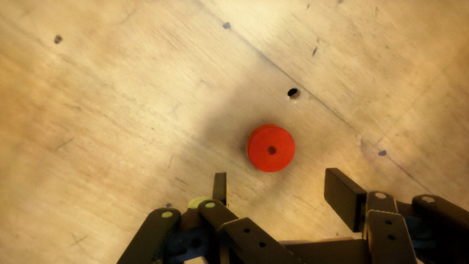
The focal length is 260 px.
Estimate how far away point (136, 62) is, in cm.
18.1
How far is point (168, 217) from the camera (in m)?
0.107
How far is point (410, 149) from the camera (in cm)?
21.2
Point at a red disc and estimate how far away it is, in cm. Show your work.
Position in the image: (253, 149)
Edge pixels: (252, 130), (287, 164)
Span in pixels = √((287 - 252)² + (164 - 130)²) = 49 px
Actual span ≈ 3.7 cm
Depth = focal length · actual span / span in pixels = 260 · 3.7 / 49 = 19.6 cm
